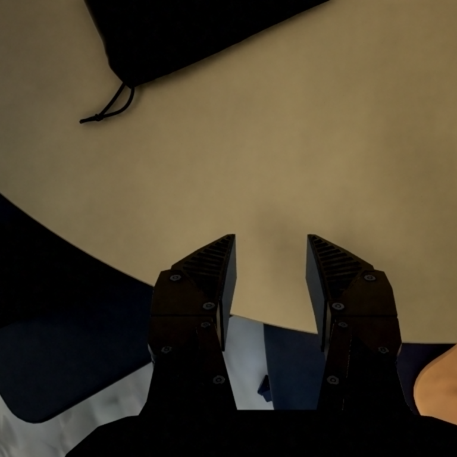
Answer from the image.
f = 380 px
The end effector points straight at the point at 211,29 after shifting 3.8 centimeters left and 12.2 centimeters up.
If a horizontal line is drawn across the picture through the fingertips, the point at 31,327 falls below it.
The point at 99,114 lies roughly 17.1 centimeters from the fingertips.
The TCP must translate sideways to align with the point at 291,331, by 3.6 centimeters right.
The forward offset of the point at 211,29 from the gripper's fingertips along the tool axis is 8.3 centimeters.
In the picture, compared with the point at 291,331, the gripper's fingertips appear higher.
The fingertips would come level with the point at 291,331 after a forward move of 29.3 centimeters.
